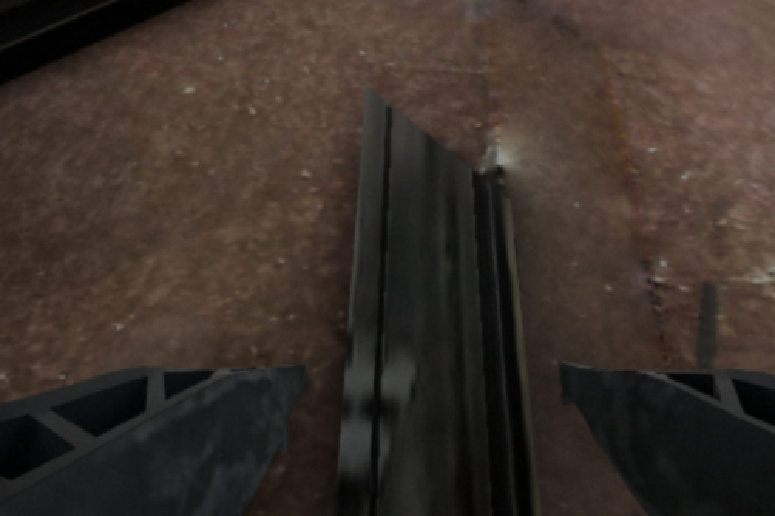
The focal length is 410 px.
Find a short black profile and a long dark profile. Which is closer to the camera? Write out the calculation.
Short black profile: at (30, 61), depth ≈ 17.3 cm
Long dark profile: at (457, 379), depth ≈ 9.9 cm
Depths: 9.9 < 17.3
Closer: long dark profile
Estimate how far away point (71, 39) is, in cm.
17.7
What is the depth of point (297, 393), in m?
0.094
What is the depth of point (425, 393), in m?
0.098
